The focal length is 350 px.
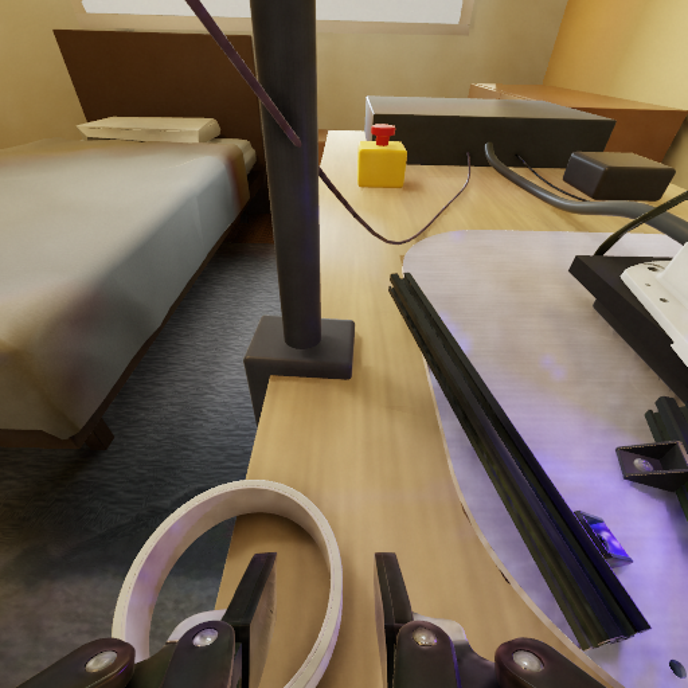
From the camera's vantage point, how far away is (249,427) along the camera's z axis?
1.138 meters

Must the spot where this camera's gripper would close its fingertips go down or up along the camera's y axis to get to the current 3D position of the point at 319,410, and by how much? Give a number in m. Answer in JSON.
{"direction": "up", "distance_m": 0.036}

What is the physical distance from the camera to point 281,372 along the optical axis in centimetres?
25.9

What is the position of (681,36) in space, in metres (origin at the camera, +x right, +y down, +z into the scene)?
(1.179, -1.071, 1.233)

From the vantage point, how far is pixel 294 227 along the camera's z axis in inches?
8.08

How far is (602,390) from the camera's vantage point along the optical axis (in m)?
0.247

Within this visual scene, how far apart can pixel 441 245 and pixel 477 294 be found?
11.3 cm

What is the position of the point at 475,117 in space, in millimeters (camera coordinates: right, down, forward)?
(257, -444, 692)

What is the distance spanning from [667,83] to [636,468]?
5.903ft

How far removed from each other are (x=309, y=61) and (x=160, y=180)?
146.7 centimetres

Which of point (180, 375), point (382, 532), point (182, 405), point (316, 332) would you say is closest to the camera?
point (382, 532)

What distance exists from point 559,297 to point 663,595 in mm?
252

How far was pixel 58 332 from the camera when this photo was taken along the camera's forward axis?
0.731 meters

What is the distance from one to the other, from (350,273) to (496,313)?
0.154 meters

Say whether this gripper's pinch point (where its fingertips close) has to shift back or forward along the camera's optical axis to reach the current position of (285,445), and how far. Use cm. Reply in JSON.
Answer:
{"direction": "forward", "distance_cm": 9.8}

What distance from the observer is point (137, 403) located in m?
1.203

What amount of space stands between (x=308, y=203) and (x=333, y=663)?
21.4cm

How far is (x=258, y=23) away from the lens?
15.2 cm

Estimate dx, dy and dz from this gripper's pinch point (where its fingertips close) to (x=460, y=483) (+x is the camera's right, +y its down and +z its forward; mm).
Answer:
(69, -5, 75)

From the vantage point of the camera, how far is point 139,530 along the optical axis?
891 millimetres

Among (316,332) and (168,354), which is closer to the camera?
(316,332)

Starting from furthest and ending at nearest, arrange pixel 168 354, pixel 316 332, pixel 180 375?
pixel 168 354 → pixel 180 375 → pixel 316 332

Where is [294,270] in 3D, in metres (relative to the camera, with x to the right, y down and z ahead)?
(-0.031, -0.046, 0.223)

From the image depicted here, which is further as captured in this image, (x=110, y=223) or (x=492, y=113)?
(x=110, y=223)

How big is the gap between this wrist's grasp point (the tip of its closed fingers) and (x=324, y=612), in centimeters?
5.0

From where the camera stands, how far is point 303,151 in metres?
0.182

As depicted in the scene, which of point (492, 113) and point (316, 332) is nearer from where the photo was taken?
point (316, 332)
